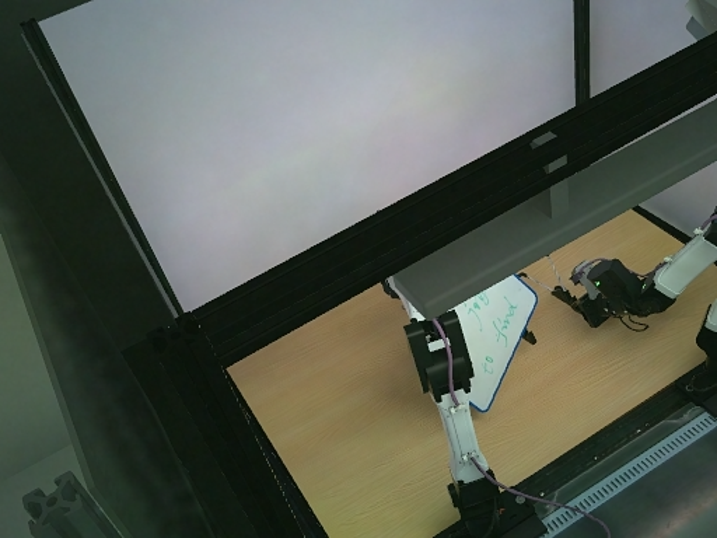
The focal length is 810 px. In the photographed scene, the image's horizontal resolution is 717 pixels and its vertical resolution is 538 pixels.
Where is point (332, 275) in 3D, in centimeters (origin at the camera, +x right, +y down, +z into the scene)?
(-2.1, 0.5, 66.0)

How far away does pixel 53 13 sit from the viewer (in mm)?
2507

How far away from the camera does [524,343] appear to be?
187.3 centimetres

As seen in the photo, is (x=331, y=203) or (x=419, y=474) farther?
(x=331, y=203)

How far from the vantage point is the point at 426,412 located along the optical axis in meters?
1.787

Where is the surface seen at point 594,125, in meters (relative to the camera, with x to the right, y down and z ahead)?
(0.211, -0.129, 0.727)

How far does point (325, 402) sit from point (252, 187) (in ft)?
1.708

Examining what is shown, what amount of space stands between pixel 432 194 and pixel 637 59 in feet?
4.775

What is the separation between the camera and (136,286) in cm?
316.3

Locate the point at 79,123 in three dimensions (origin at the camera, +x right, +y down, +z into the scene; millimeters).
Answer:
(-537, -279, 1561)

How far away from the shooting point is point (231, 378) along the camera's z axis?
206.2 cm

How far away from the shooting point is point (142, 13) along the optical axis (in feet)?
5.016

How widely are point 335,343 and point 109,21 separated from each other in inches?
35.63

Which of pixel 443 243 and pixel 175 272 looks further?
pixel 175 272

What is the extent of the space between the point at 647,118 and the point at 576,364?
3.639 ft

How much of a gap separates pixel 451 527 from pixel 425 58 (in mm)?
1039

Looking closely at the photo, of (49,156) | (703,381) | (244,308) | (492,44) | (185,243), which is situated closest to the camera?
(244,308)

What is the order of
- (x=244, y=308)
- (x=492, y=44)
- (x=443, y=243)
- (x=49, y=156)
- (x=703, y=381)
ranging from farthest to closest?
1. (x=49, y=156)
2. (x=492, y=44)
3. (x=703, y=381)
4. (x=443, y=243)
5. (x=244, y=308)

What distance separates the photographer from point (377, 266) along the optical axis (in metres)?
0.692

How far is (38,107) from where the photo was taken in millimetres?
2631

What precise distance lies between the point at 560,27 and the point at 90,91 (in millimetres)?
1164

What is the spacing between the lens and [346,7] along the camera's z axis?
5.658ft

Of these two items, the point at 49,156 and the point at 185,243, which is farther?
the point at 49,156
